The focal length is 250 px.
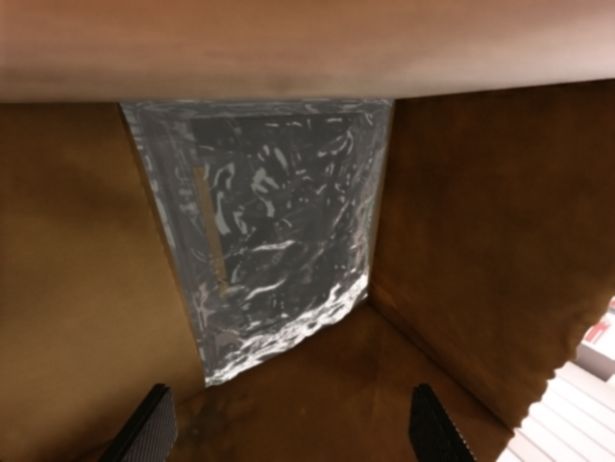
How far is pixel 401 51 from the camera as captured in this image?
0.03 meters

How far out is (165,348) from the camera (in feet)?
0.57

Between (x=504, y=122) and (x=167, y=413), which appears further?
(x=504, y=122)

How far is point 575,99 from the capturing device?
0.12 m

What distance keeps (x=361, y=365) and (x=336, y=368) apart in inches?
0.93

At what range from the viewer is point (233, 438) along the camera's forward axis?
17.9cm

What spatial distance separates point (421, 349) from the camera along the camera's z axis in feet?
0.79

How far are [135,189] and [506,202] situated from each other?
0.21 metres

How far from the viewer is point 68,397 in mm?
151

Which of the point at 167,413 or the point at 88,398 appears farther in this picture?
the point at 88,398

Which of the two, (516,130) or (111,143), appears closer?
(111,143)

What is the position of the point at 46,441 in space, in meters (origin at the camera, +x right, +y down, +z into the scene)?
(-0.163, 0.131, 0.154)

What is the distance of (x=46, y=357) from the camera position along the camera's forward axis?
0.14 metres

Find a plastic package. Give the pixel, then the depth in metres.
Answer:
(239, 172), 0.128 metres

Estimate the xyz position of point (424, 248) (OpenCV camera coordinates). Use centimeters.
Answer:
(9.9, 1.5, 21.0)

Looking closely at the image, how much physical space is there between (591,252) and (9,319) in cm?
29.2

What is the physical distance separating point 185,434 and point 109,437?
0.175 ft

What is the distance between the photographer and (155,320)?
0.530 feet
